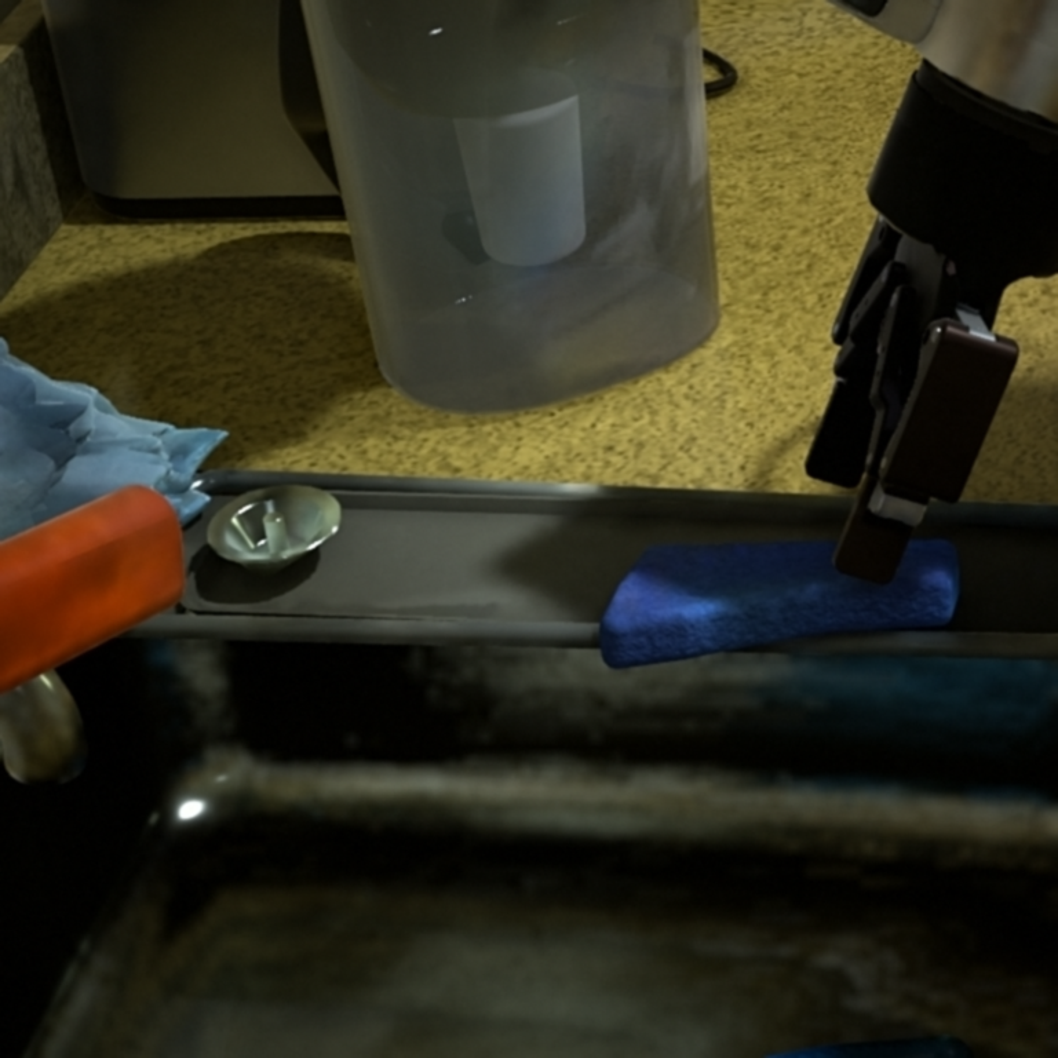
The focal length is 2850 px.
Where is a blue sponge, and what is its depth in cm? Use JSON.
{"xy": [661, 626], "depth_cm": 101.5}
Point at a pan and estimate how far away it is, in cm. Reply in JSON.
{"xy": [128, 557], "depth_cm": 61.8}
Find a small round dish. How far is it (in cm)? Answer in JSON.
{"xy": [281, 518], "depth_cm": 112.2}
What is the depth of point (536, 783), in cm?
122.4
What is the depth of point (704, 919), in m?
1.160
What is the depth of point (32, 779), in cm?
83.6
